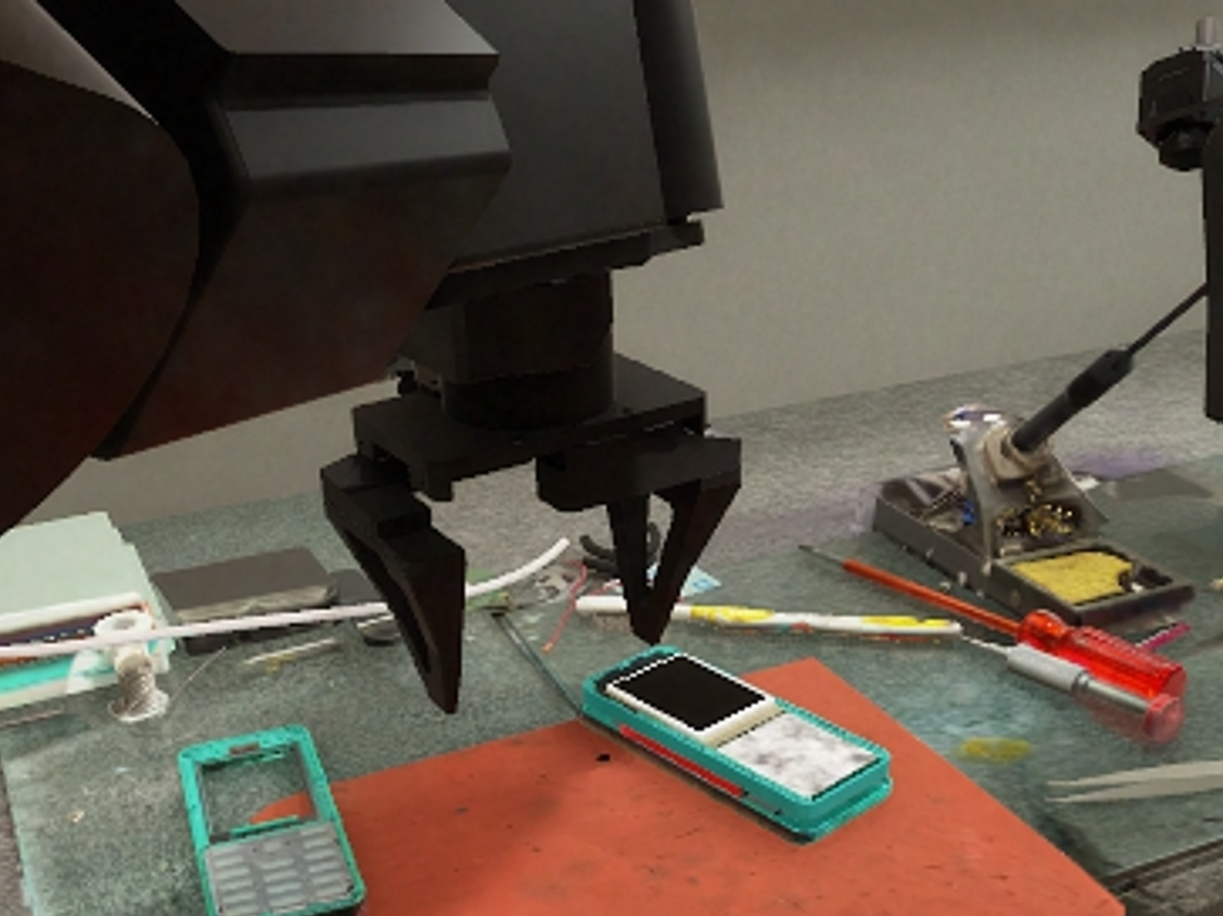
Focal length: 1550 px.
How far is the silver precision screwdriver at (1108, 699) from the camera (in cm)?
64.3
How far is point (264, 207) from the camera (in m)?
0.24
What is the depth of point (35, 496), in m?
0.25
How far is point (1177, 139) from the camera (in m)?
0.51
